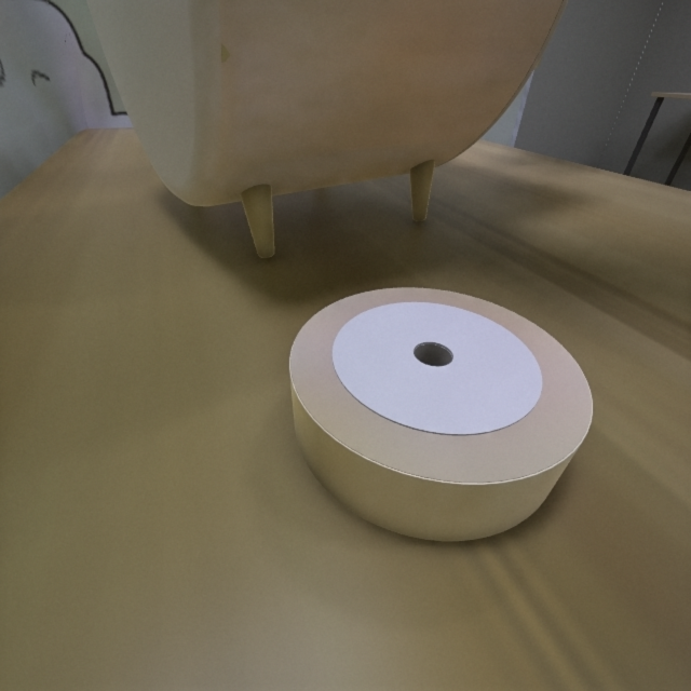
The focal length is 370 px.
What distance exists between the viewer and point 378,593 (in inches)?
2.97

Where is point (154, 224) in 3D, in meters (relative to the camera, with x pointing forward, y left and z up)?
(0.244, 0.127, 0.081)

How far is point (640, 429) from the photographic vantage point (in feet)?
0.368

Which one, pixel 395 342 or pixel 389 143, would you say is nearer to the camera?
pixel 395 342

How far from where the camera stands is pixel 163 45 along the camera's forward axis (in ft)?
0.453

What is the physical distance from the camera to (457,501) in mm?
73

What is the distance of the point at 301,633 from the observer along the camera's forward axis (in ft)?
0.229

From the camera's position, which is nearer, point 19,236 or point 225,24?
point 225,24

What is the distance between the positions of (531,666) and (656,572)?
3.7 cm

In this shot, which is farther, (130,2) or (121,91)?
(121,91)

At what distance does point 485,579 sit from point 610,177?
45.7 centimetres

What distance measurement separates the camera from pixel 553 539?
0.085m

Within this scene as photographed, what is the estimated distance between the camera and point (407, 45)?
0.472 ft

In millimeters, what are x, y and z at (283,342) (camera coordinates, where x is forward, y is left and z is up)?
(143, 24, 1)

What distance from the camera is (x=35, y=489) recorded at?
0.302ft

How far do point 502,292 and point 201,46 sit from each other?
154 millimetres

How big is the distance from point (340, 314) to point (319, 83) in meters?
0.091
